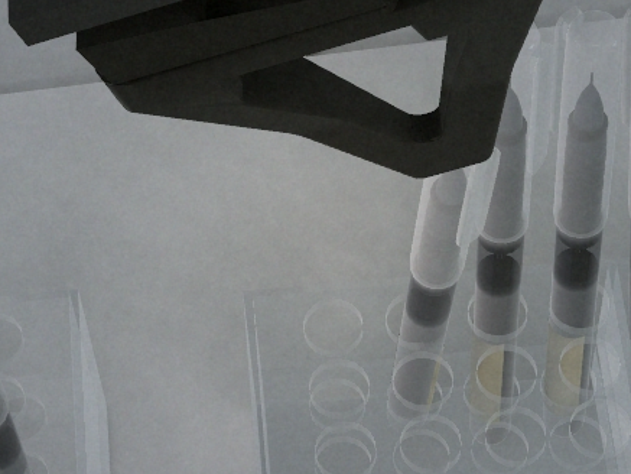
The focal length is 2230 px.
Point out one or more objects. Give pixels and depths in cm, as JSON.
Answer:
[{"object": "standing pen", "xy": [451, 213], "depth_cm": 41.5}]

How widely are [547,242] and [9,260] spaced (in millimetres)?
132

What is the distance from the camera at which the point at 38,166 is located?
1.846 feet

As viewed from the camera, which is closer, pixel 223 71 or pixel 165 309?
pixel 223 71

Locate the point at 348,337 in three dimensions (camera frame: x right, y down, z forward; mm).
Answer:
(8, 24, 534)

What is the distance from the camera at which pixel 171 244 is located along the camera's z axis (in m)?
0.55

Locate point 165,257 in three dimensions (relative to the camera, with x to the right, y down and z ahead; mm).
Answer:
(-37, 5, 547)

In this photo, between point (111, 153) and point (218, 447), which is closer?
point (218, 447)

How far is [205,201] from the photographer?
556 mm

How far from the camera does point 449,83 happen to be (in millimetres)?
355

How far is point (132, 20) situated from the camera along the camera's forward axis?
0.31 m

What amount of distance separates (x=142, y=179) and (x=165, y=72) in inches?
9.50

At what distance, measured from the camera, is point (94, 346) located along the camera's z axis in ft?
1.76

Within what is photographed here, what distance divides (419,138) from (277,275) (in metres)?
0.18

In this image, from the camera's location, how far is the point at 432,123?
1.222 feet

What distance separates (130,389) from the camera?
529 millimetres

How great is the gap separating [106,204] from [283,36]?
0.809ft

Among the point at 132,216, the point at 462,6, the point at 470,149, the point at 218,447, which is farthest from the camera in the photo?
the point at 132,216
